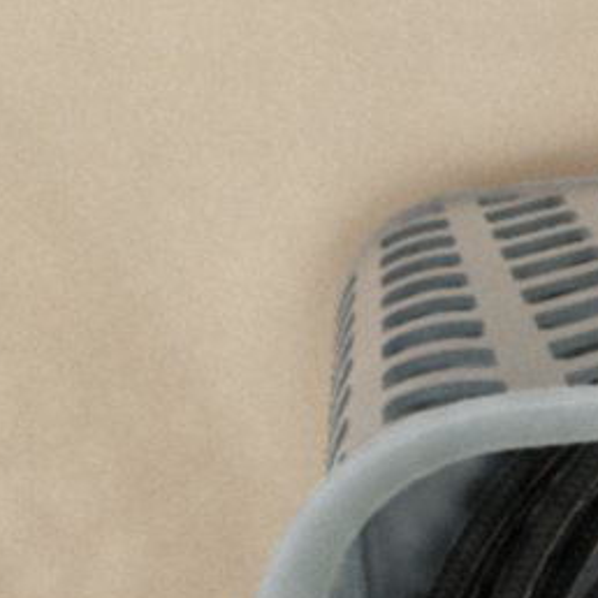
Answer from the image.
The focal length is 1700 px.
The surface at (68, 334) lies at a distance from the surface at (520, 119) of about 3.1 inches.
The distance between the camera and the surface at (68, 334) comes out to 10.6 inches.
The direct distance between the surface at (207, 22) and the surface at (441, 471) works out to 3.1 inches.
